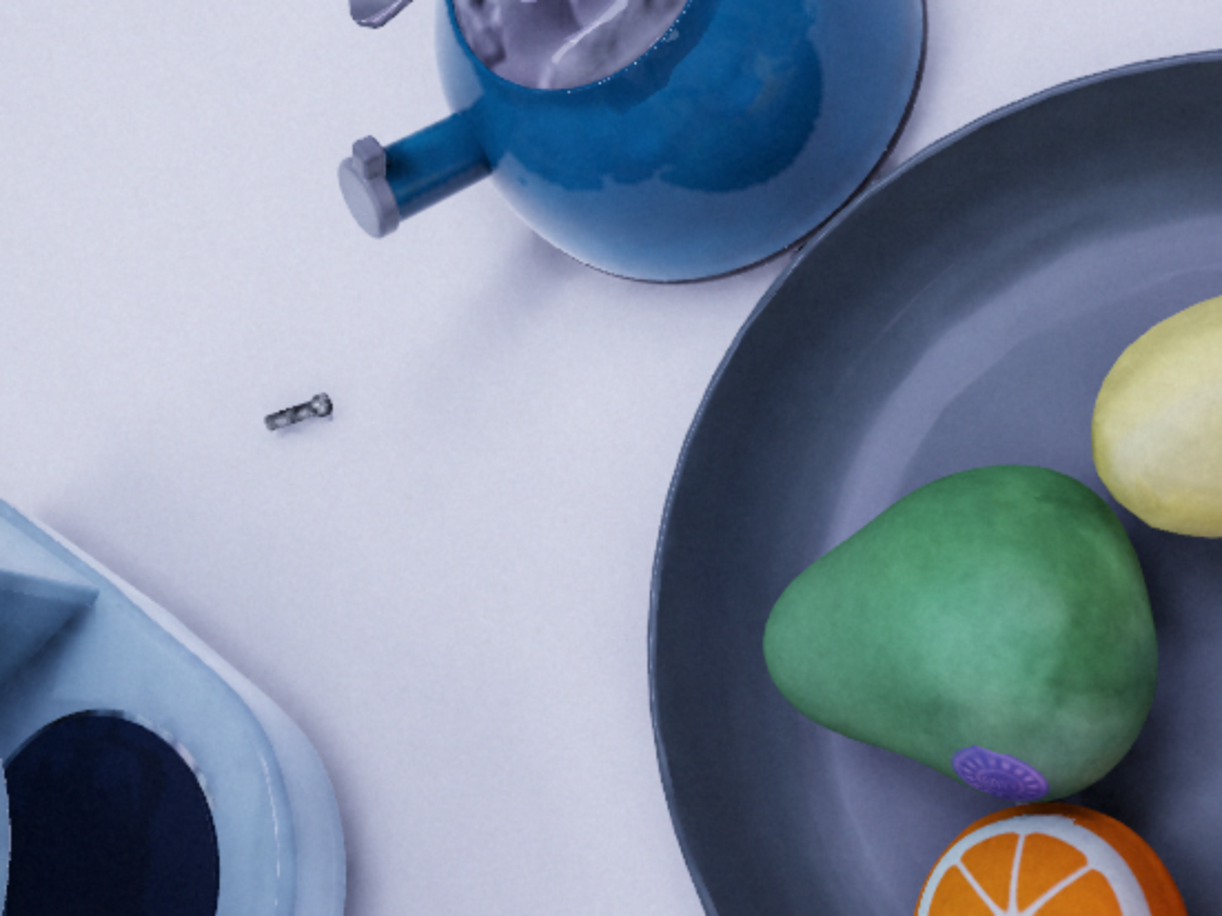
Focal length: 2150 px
the green toy vegetable at <1021, 582> measured width: 2.8 inches
greater camera distance (the blue kettle at <684, 196>, the green toy vegetable at <1021, 582>): the blue kettle
